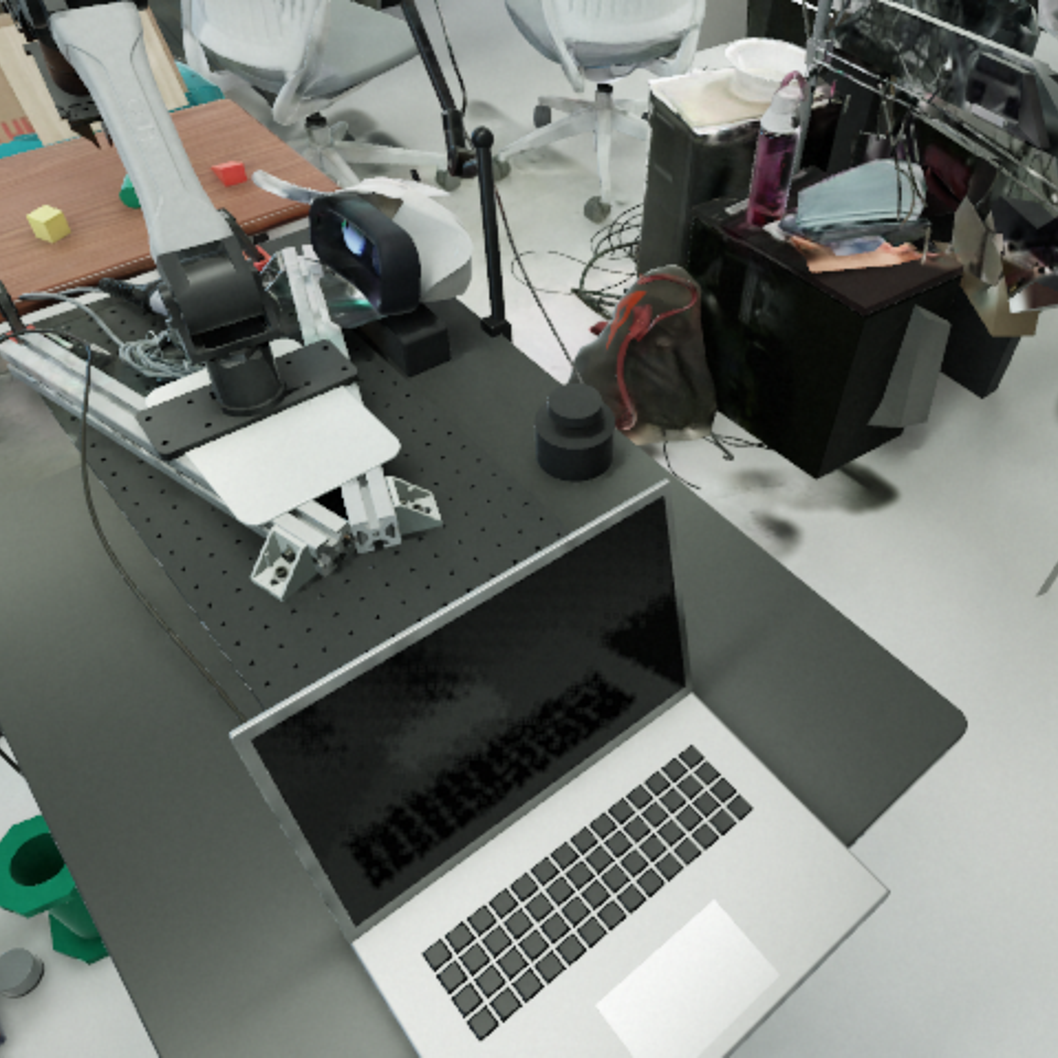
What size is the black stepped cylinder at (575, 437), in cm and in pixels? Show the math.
Actual size ≈ 9.7 cm
Edge pixels: (575, 383), (575, 482)
Apparent size = 482 - 383 = 99 px
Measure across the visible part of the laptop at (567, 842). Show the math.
Actual size ≈ 31.1 cm
Edge pixels: (360, 963), (742, 741)
Apparent size = √((742 - 360)² + (963 - 741)²) = 442 px
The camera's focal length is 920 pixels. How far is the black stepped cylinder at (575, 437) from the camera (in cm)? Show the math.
Depth = focal length × actual size / apparent size = 920 × 9.7 / 99 = 90.1 cm
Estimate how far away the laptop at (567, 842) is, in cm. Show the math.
Depth = focal length × actual size / apparent size = 920 × 31.1 / 442 = 64.7 cm
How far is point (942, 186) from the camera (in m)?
1.873
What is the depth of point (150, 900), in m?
0.630
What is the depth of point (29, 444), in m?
0.913
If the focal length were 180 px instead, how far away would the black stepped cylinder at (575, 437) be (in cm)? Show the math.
Depth = focal length × actual size / apparent size = 180 × 9.7 / 99 = 17.6 cm
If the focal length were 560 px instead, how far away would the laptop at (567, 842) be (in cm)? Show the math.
Depth = focal length × actual size / apparent size = 560 × 31.1 / 442 = 39.4 cm
